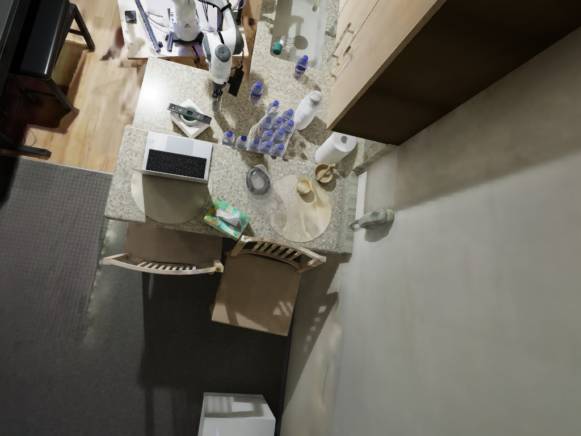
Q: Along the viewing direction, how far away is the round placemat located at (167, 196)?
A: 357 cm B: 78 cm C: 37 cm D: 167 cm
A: D
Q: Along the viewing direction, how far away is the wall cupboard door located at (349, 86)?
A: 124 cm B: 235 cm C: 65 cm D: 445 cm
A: A
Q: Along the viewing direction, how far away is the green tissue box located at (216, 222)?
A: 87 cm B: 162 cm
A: B
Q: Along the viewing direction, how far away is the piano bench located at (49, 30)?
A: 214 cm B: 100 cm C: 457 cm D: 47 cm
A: A
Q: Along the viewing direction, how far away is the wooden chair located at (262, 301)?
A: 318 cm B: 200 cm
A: B
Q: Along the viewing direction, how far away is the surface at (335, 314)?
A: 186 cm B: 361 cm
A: A
